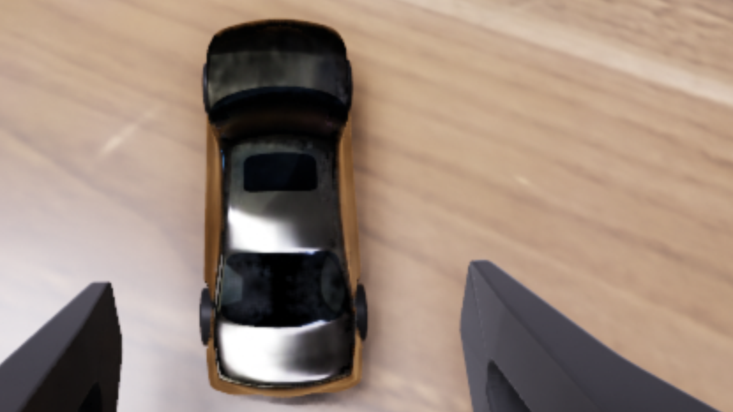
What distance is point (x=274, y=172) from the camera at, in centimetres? Roughly 13 centimetres.
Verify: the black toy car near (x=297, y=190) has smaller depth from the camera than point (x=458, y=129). Yes.
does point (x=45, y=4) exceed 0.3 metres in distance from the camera No.
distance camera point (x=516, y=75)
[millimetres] Roughly 166 millimetres.
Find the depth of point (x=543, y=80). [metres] Roughly 0.17 metres.
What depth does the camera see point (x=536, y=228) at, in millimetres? Roughly 155 millimetres.
